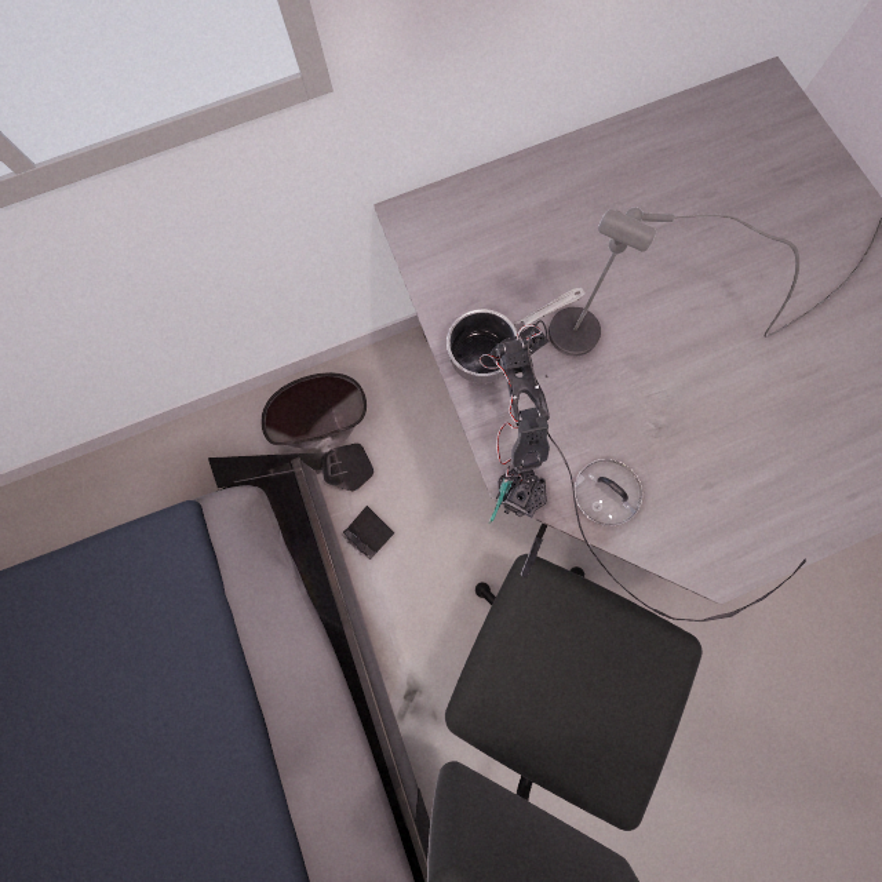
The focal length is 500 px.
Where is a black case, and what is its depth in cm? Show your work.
Location: (374, 529)
Edges: (354, 520), (383, 546)
Size in the image = sqrt((383 - 354)^2 + (546 - 520)^2) = 39 px
True size ≈ 14.1 cm
Depth = focal length * true size / size in the image = 500 * 14.1 / 39 = 180.8 cm
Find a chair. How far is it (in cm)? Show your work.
Location: (545, 641)
Edges: (445, 709), (665, 762)
Size in the image = sqrt((665 - 445)^2 + (762 - 709)^2) = 226 px
True size ≈ 52.0 cm
Depth = focal length * true size / size in the image = 500 * 52.0 / 226 = 115.0 cm
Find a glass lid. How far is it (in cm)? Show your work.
Location: (616, 500)
Edges: (609, 459), (609, 526)
Size in the image = 526 - 459 = 67 px
True size ≈ 14.4 cm
Depth = focal length * true size / size in the image = 500 * 14.4 / 67 = 107.5 cm
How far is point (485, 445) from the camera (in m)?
1.122
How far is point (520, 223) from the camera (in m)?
1.254
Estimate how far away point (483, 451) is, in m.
1.120
